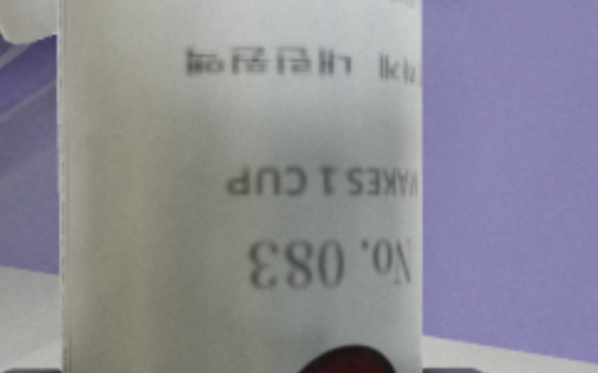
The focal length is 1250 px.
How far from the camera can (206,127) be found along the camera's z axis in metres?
0.072

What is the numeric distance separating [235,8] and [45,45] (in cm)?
14.1

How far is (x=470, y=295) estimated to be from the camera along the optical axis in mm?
237

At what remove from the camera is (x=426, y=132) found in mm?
223

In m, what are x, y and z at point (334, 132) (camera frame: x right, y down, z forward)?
(0.002, -0.003, 0.073)

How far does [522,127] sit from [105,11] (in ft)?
0.523

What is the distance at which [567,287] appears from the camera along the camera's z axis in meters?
0.240

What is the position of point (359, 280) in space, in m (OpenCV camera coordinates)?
(0.004, 0.006, 0.074)

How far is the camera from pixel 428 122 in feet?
0.729

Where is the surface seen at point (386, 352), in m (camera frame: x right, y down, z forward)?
(0.005, 0.010, 0.075)

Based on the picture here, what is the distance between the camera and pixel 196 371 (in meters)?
0.071

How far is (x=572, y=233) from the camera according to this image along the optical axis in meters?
0.235

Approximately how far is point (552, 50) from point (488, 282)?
45 mm

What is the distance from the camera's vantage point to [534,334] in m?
0.243

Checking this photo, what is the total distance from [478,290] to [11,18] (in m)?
0.104

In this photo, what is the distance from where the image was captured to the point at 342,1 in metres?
0.074

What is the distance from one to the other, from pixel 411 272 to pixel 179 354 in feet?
0.053
